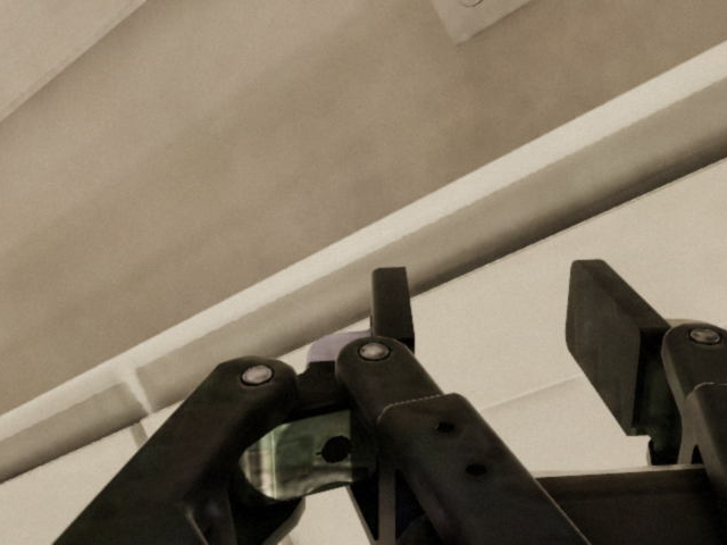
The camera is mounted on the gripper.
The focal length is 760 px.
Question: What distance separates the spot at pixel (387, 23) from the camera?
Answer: 66.5 cm.

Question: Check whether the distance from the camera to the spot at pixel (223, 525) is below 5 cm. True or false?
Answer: False.

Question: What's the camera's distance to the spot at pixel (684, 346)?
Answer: 12.3 cm.

